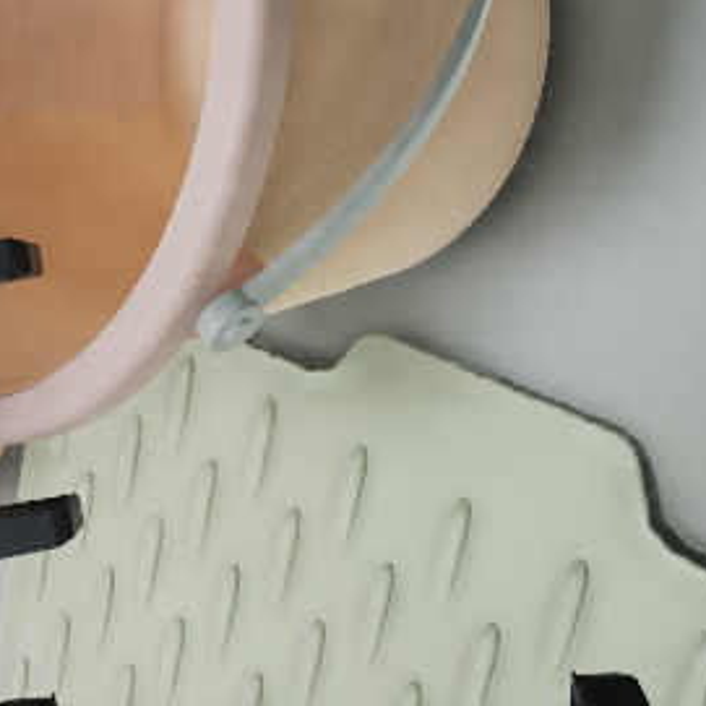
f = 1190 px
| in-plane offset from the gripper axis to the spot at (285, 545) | 0.3 centimetres to the right and 11.2 centimetres down. |
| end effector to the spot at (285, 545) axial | 21.2 centimetres. |
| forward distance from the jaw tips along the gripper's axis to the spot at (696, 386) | 14.7 centimetres. |
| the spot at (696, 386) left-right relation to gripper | Right. |
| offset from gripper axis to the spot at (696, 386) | 11.1 centimetres to the right and 2.2 centimetres down. |
